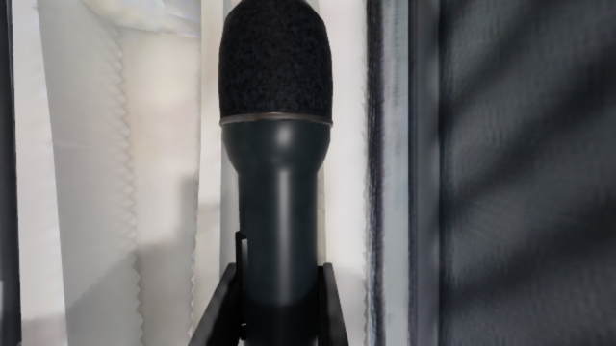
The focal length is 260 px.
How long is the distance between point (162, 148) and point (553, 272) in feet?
0.598

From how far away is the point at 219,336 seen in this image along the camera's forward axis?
0.090 m

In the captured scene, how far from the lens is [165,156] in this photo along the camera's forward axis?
5.72 inches

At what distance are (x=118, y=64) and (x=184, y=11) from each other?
0.152ft

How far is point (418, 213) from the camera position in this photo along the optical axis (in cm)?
12.1

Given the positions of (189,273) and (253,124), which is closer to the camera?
(253,124)

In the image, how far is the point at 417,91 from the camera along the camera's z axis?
0.121 metres

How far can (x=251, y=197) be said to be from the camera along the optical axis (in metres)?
0.101

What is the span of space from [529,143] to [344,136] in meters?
0.070

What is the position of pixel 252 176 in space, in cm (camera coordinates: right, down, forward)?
(-2.1, 0.1, 10.0)

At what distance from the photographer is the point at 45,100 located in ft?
0.311

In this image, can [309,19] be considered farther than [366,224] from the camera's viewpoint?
No

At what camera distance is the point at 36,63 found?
0.308 ft

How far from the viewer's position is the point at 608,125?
0.254 feet

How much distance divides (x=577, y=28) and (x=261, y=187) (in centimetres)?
11.8

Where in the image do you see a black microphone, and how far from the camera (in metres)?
(269, 107), 0.090 metres

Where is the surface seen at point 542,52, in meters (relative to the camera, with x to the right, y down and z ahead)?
(0.082, -0.042, 0.090)

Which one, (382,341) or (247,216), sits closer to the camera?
(247,216)
